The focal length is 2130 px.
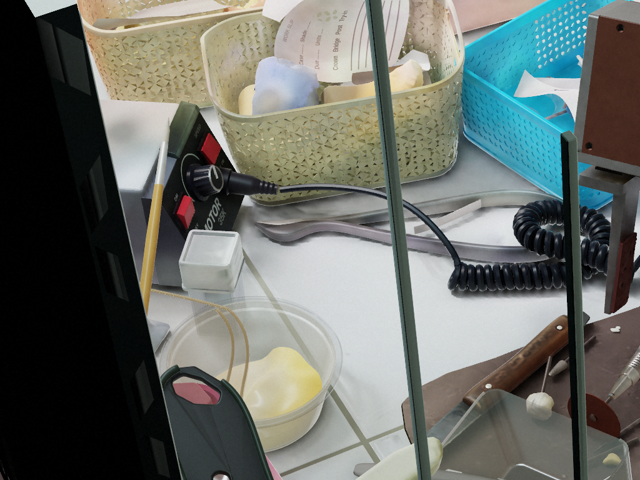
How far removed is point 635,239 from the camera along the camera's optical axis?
1.189 m

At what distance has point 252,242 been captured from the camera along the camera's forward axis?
1383mm

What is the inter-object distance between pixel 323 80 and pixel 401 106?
0.101m

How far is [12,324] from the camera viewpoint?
0.910 meters

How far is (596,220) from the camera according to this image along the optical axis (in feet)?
4.397

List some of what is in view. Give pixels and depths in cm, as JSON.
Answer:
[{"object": "folded work order", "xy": [548, 85], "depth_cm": 142.7}, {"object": "thin curved gray strip", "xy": [334, 222], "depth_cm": 137.6}, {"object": "black coiled handpiece cord", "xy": [494, 277], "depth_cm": 131.4}]

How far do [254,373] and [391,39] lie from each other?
28.0 centimetres

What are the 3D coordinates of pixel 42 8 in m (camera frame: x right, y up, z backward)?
(-0.070, 0.058, -0.537)

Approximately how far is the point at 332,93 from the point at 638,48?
0.316 m

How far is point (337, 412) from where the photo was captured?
126.1cm

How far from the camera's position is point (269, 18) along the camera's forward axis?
56.44 inches

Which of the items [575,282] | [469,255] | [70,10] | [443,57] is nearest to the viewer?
[575,282]

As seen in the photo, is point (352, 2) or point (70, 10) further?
point (352, 2)

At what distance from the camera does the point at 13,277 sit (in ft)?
2.626

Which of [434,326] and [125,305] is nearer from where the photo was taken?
[125,305]

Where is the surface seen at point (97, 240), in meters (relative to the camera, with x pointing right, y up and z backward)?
(-0.061, 0.000, -0.585)

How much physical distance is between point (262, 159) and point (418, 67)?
0.123 metres

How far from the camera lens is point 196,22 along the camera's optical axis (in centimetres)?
143.6
